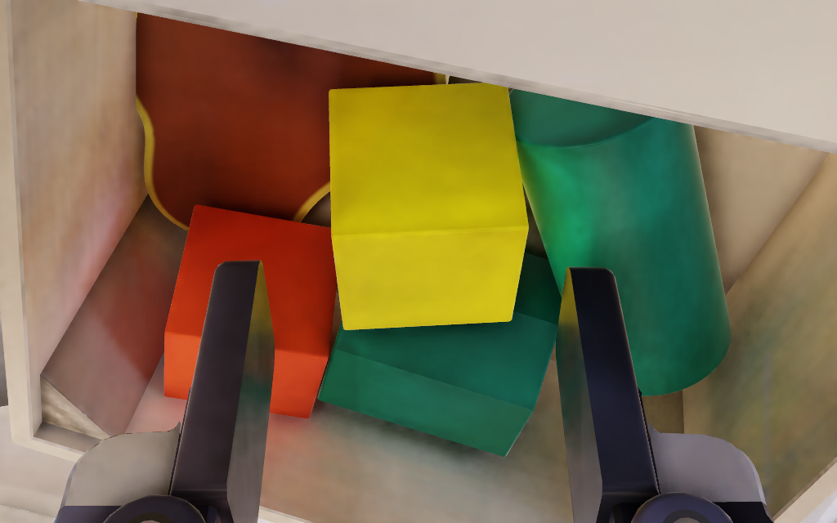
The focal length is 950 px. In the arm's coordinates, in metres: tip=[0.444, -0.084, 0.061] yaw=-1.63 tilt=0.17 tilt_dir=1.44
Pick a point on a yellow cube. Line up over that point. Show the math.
Yellow cube: at (436, 248)
Going straight down, the gripper lands at: (426, 269)
Gap right in the picture ≈ 0.003 m
Gap up in the picture ≈ 0.006 m
Picture right, in the arm's axes = (cos(yaw), sin(yaw)) = (cos(-1.63), sin(-1.63)) = (-0.059, -0.998)
Picture up, in the arm's axes = (-sin(yaw), cos(yaw)) = (0.998, -0.059)
Move = gap right × picture right + gap up × picture up = 0.003 × (-0.059, -0.998) + 0.006 × (0.998, -0.059) = (0.006, -0.003) m
Target = tip + move = (0.444, -0.084) + (0.006, -0.003) = (0.450, -0.087) m
Distance to move = √(0.006² + (-0.003)²) = 0.007 m
Lined up before the move (within 0.02 m)? 0.007 < 0.02, so yes
